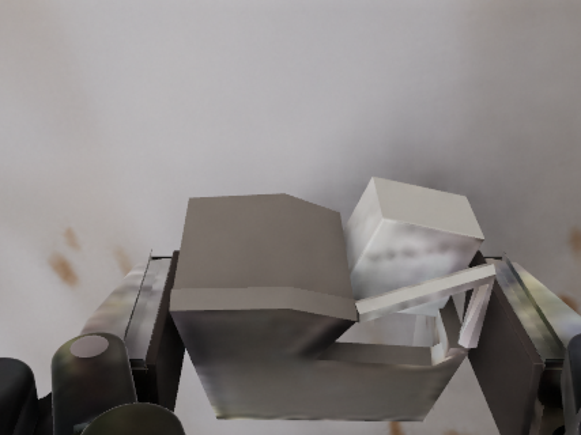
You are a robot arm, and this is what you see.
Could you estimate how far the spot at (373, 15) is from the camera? 161mm
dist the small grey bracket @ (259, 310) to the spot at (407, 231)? 31mm
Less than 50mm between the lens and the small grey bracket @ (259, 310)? no
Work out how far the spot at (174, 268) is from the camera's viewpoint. 127mm
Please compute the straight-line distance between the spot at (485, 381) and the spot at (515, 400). 15mm
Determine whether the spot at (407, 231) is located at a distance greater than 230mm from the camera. no
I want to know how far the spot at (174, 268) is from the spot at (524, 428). 62mm
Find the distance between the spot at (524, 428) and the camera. 108mm
